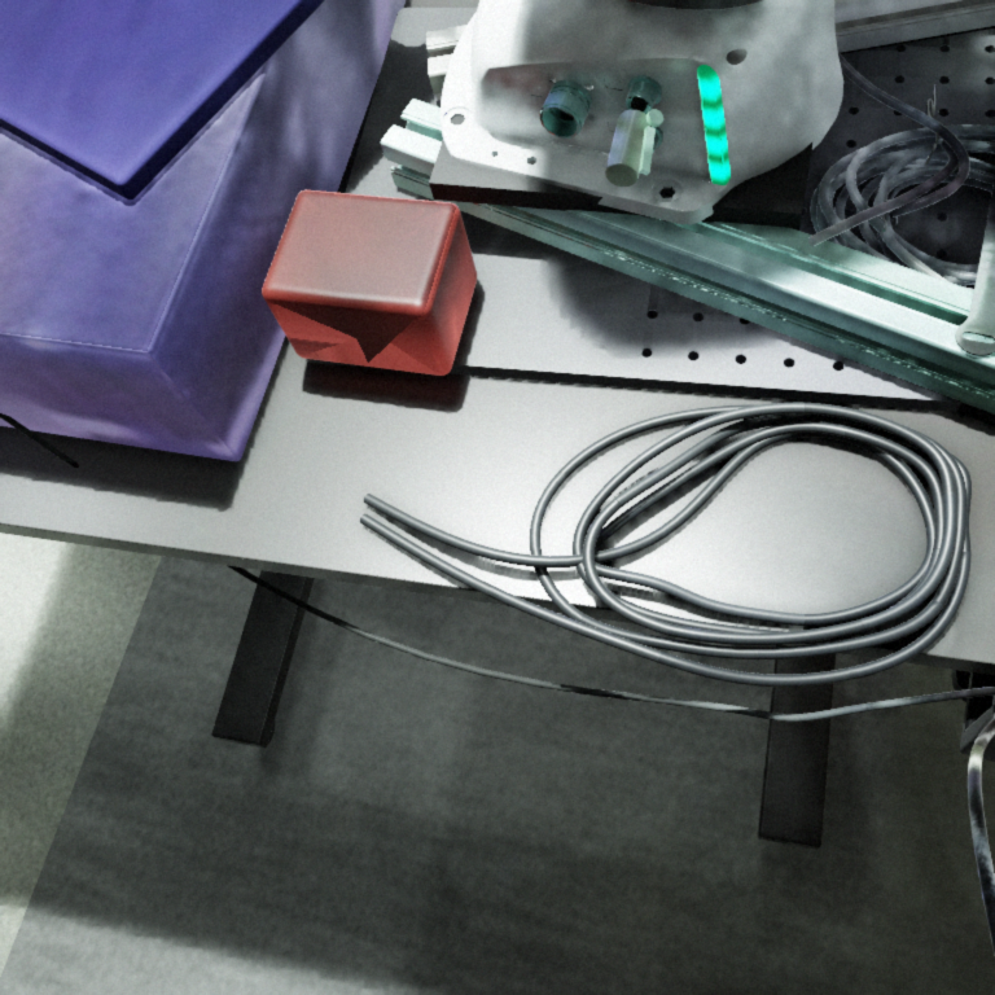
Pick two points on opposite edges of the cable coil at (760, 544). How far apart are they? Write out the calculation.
Actual span ≈ 28.5 cm
Edges: (395, 544), (970, 544)
Span in pixels = 970 − 395 = 575 px
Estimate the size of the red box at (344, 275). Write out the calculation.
Actual span ≈ 11.3 cm
Edges: (270, 266), (473, 292)
Span in pixels = √((473 − 270)² + (292 − 266)²) = 205 px
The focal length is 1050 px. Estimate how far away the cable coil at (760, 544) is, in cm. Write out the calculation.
Distance = focal length × actual span ÷ span in pixels = 1050 × 28.5 ÷ 575 = 52.0 cm
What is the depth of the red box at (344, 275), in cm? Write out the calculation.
Distance = focal length × actual span ÷ span in pixels = 1050 × 11.3 ÷ 205 = 57.9 cm
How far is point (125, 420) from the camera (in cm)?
58.5
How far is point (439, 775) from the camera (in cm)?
142.1
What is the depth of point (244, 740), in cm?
138.8
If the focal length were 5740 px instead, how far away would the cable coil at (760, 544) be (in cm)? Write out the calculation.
Distance = focal length × actual span ÷ span in pixels = 5740 × 28.5 ÷ 575 = 284.5 cm
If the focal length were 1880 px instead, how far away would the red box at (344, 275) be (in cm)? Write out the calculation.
Distance = focal length × actual span ÷ span in pixels = 1880 × 11.3 ÷ 205 = 103.6 cm
